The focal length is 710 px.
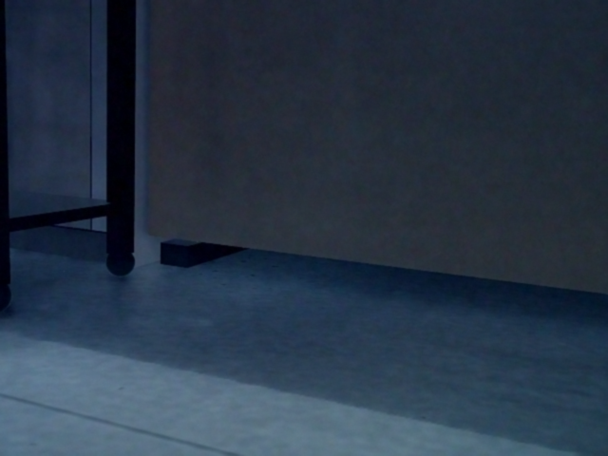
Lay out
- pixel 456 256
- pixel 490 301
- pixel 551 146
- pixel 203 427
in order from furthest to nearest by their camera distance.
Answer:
pixel 490 301
pixel 456 256
pixel 551 146
pixel 203 427

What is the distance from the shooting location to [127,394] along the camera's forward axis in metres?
0.521

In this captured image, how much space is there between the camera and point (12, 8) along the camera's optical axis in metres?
0.963

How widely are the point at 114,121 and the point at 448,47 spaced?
0.397 metres

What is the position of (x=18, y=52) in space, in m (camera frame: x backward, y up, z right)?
(-0.969, 0.240, -0.390)

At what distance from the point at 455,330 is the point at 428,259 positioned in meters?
0.103

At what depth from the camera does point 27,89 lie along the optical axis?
3.185 ft

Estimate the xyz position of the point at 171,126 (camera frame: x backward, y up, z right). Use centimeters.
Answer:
(-91.4, 13.1, -17.1)

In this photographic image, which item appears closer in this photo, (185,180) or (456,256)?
(456,256)

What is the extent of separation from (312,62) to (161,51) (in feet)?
0.688

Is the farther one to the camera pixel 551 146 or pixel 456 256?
pixel 456 256

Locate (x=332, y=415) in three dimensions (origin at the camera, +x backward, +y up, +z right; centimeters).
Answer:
(-50.1, -13.3, 2.0)

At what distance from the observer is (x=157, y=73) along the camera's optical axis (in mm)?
913

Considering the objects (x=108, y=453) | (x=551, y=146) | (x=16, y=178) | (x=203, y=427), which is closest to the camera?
(x=108, y=453)

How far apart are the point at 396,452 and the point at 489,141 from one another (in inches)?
16.18

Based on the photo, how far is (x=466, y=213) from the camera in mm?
775

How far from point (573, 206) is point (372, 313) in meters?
0.237

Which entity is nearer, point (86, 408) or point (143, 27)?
point (86, 408)

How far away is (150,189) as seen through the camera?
939 millimetres

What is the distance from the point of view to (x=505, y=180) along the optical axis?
75.4 cm

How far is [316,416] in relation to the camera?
49.8cm

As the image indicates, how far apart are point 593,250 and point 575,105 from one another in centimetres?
14.9

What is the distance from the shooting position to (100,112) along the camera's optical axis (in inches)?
36.47
